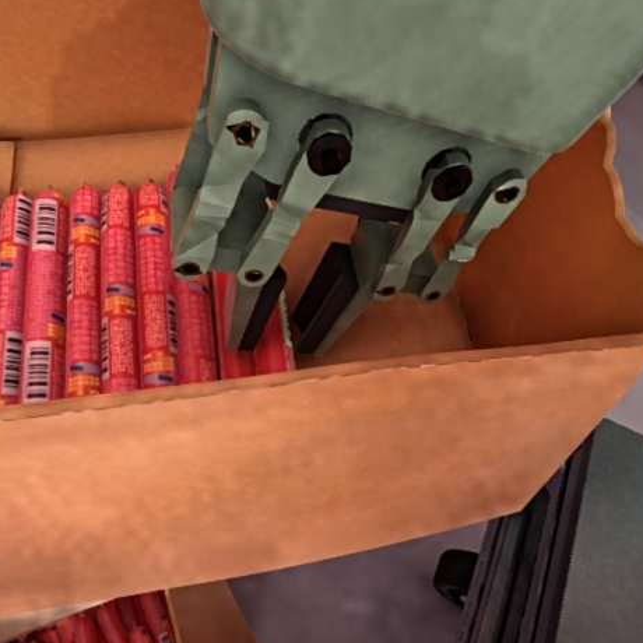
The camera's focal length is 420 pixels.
Operator: Would pixel (487, 345) be more than 10 cm from the camera in this shot?
Robot: Yes.
Operator: Which is at less depth: pixel (108, 200) or pixel (76, 466)?
Robot: Pixel (76, 466).
Operator: What is the distance between the camera and pixel (49, 91)? A rough figure will do.
Robot: About 24 cm.
Operator: Estimate how far from the lens pixel (407, 461) is. A rough figure will do.
Robot: About 13 cm.
Operator: Does pixel (404, 51) appear closer to the camera than pixel (0, 404) in this picture?
Robot: Yes.
Operator: How far does pixel (49, 91) sit from pixel (76, 466)? A rough figure will do.
Robot: About 23 cm.
